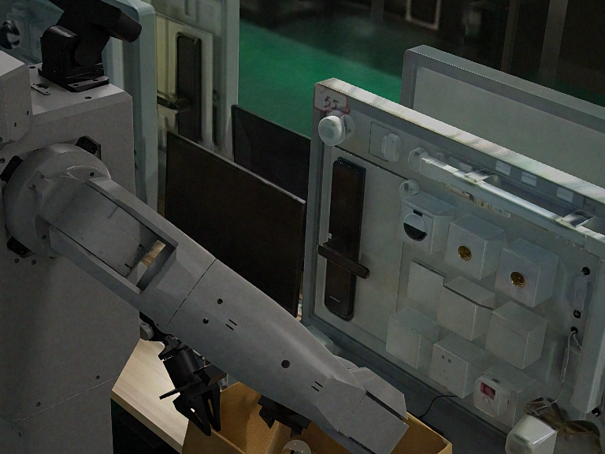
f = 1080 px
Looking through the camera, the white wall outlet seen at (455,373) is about 7.0ft away.
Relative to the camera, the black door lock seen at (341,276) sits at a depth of 7.7ft.
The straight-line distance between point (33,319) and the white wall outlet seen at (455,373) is 3.0ft.
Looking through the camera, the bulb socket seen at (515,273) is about 6.4ft away.
